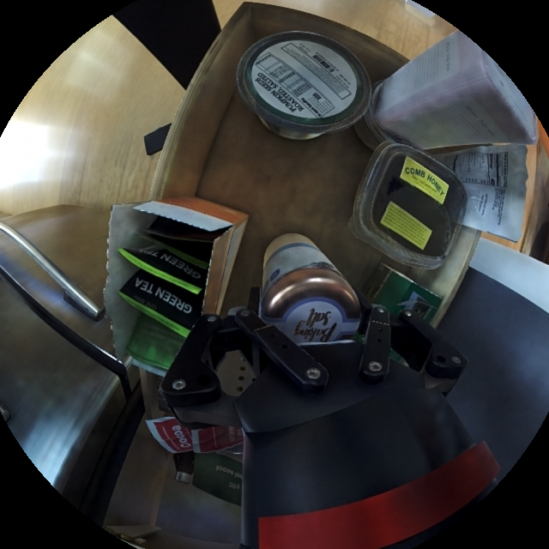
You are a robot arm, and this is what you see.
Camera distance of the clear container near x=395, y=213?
Approx. 17.5 centimeters.
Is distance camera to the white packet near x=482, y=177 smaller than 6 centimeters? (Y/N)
N.
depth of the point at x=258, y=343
Approx. 9.2 centimeters.
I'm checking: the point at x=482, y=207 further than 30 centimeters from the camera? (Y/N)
N.
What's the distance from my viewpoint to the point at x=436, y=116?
Approx. 8.4 centimeters.
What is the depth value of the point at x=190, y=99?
Approx. 11.7 centimeters.
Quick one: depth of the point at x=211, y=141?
Approx. 19.8 centimeters.
